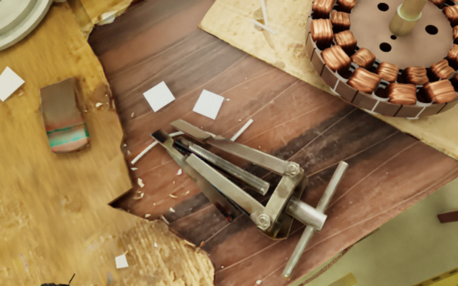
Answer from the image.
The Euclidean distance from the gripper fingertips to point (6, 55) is 33.0cm.
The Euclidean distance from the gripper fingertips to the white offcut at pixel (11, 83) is 30.7cm.
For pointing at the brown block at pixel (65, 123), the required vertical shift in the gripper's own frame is down.
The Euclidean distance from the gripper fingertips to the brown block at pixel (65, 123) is 25.1cm.
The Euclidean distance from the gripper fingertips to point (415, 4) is 24.0cm.
